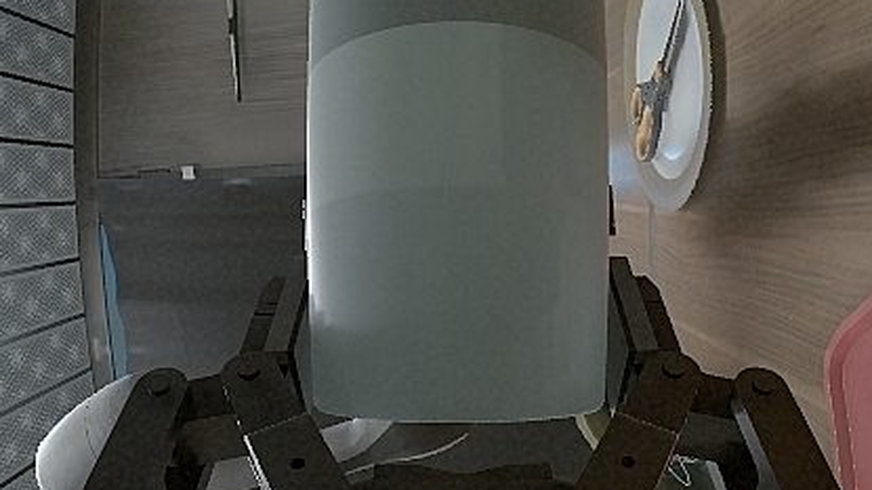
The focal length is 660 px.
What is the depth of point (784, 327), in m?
0.397
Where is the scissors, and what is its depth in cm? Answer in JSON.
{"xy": [650, 95], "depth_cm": 62.2}
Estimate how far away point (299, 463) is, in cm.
10.4
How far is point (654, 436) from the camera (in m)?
0.106
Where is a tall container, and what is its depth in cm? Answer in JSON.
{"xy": [494, 217], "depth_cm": 12.6}
